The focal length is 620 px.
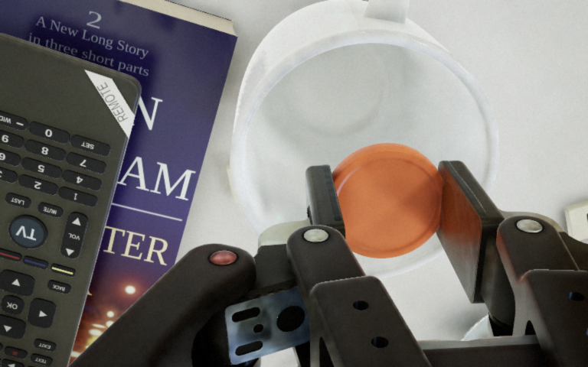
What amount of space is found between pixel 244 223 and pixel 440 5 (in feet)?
0.448

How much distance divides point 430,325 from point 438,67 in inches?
6.56

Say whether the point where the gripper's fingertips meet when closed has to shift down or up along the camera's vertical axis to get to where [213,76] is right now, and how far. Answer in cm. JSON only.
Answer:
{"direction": "up", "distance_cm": 4.6}

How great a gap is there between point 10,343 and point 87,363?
0.202 metres

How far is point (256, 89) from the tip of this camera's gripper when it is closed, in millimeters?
47

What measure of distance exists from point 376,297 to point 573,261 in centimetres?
4.2

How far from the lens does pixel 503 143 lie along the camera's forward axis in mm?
298

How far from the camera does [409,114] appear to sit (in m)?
0.271

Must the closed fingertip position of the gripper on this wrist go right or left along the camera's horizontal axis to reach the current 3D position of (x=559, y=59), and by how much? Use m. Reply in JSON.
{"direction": "right", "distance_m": 0.095}

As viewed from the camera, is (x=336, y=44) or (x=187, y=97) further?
(x=187, y=97)

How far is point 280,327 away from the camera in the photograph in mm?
123

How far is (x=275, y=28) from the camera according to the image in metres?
0.229

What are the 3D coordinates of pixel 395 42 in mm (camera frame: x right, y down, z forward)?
(28, -39, 174)

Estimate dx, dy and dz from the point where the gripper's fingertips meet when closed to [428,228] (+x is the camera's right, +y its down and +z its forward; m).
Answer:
(0.012, 0.009, -0.002)

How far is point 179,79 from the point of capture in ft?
0.813

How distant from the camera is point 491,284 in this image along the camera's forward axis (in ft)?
0.437

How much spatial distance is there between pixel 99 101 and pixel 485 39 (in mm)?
167

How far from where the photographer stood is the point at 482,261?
138 mm

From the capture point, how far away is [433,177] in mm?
164

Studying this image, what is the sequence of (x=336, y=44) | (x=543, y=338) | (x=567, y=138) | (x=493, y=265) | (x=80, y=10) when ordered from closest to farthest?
1. (x=543, y=338)
2. (x=493, y=265)
3. (x=336, y=44)
4. (x=80, y=10)
5. (x=567, y=138)

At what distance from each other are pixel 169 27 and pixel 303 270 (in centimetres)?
15.4

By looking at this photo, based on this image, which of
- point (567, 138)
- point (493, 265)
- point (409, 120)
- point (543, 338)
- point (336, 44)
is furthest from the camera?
point (567, 138)

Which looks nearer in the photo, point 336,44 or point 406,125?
point 336,44

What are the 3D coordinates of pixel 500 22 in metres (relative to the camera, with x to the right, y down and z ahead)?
(0.090, -0.071, 0.273)

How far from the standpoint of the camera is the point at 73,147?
23.1 cm

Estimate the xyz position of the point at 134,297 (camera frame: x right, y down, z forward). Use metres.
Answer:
(-0.074, 0.053, 0.290)

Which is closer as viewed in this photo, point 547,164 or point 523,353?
point 523,353
